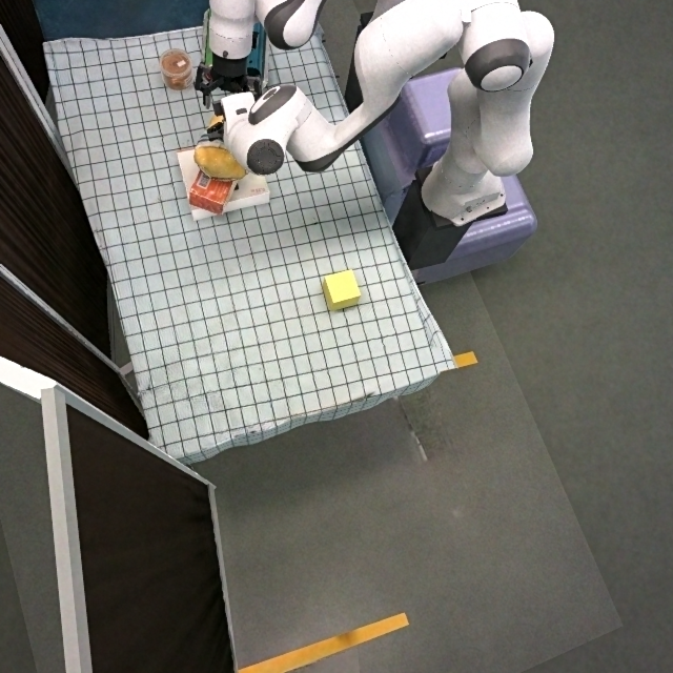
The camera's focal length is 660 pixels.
how far is the yellow block at (337, 290) from the surface at (476, 163) in real life
Roughly is fine.
=> 0.4 metres
Note to self: check how much farther the surface at (511, 224) is from the camera than the yellow block at (337, 290). Roughly is fine.
=> 0.6 metres
The surface at (476, 163) or the surface at (256, 25): which one is nearer the camera?
=> The surface at (476, 163)
